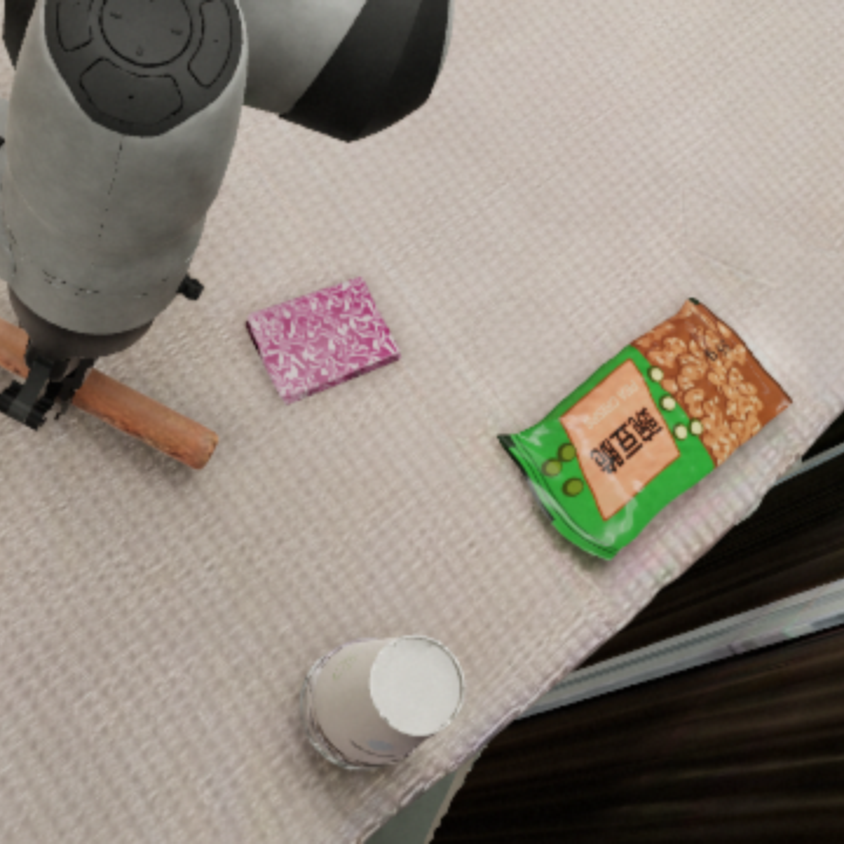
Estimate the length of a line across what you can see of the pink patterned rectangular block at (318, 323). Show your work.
Actual span: about 5.8 cm
Opposite edges: (307, 294), (340, 377)
Span in pixels = sqrt((340 - 307)^2 + (377 - 294)^2) = 89 px
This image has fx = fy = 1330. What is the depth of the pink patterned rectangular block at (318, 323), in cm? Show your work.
Depth = focal length * actual span / span in pixels = 1330 * 5.8 / 89 = 86.7 cm
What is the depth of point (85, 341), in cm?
62.6
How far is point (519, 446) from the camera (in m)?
0.854
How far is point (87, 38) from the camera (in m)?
0.452
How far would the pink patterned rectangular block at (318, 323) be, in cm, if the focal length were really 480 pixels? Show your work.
Depth = focal length * actual span / span in pixels = 480 * 5.8 / 89 = 31.3 cm
